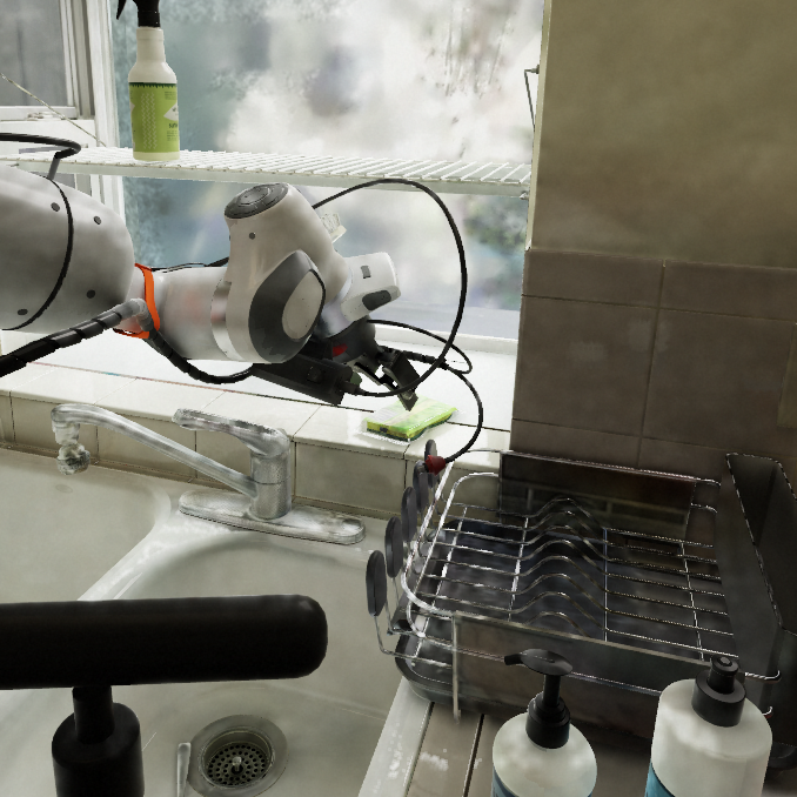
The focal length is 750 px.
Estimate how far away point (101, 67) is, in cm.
142.4
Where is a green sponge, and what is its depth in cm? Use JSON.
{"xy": [432, 416], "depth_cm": 102.1}
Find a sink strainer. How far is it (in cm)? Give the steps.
Location: (239, 762)
Edges: (200, 758), (272, 758)
Span in the image = 272 - 200 = 72 px
Real span ≈ 8.3 cm
Distance from the camera = focal length × real span / span in the image = 750 × 8.3 / 72 = 86.5 cm
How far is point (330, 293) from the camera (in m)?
0.793
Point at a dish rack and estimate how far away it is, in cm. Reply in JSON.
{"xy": [772, 542], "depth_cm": 77.7}
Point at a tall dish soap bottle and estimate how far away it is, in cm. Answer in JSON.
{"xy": [683, 795], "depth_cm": 43.2}
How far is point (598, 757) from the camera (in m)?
0.622
